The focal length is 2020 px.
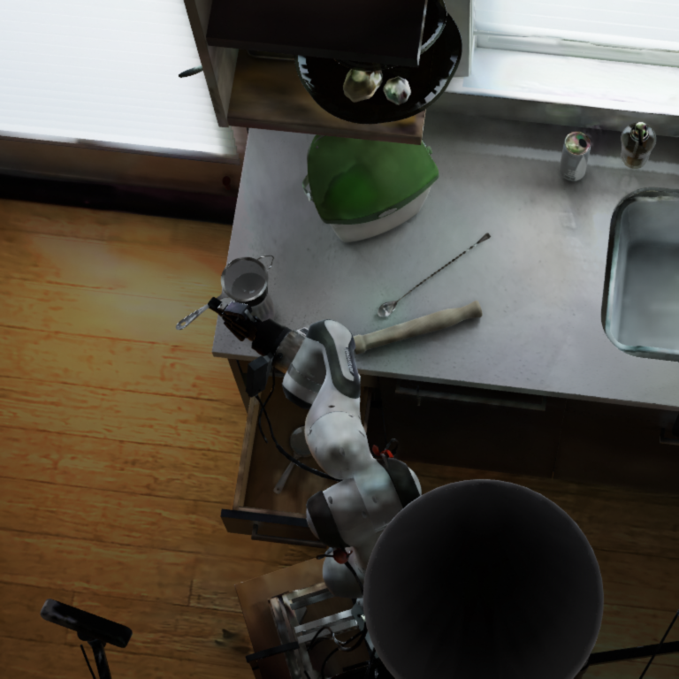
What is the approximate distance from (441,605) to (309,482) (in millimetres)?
1977

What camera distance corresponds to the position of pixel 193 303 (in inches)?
213.57

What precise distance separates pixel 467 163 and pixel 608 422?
66.6 cm

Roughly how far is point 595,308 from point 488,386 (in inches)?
11.44

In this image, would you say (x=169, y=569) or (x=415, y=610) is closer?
(x=415, y=610)

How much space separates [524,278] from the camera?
4428 millimetres

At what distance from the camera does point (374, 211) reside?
4263 millimetres

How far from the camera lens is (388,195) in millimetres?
4274

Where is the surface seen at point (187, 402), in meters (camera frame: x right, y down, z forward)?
(-0.400, 0.167, 5.338)

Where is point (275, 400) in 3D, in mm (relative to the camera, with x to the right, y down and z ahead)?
(-149, 143, 4691)

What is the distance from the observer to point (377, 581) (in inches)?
105.27

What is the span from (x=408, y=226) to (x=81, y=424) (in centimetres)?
128.4

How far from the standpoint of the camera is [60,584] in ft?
17.07

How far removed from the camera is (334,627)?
4348 mm

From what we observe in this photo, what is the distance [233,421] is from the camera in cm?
531.5

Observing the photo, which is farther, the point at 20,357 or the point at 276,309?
the point at 20,357
